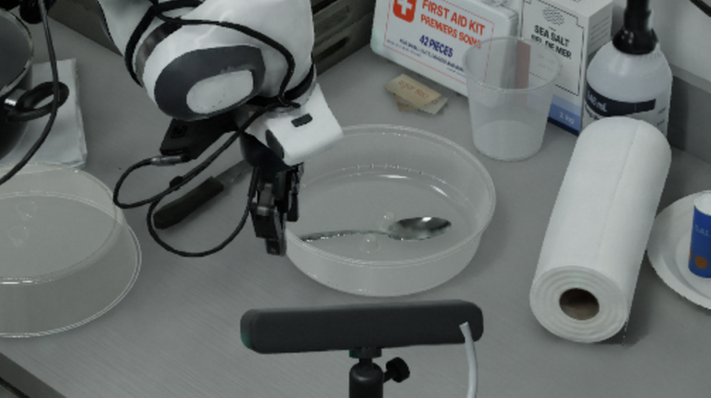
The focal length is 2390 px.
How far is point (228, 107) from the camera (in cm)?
229.4
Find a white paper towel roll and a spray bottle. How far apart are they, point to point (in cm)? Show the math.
White paper towel roll: at (588, 199), depth ≈ 256.8 cm
Spray bottle: at (636, 85), depth ≈ 267.7 cm
Offset in the image plane ≈ 14.2 cm
Depth offset = 267.7 − 256.8 = 10.9 cm
Total distance = √(offset in the image plane² + depth offset²) = √(14.2² + 10.9²) = 17.9 cm
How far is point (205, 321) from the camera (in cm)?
258.2
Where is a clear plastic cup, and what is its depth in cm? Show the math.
Position in the image: (518, 115)
Edge pixels: (511, 35), (511, 160)
Size in the image = 160 − 35 = 125 px
Real size ≈ 14.7 cm
Depth = focal length × real size / size in the image = 2390 × 14.7 / 125 = 281.1 cm
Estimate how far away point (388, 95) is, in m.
2.916
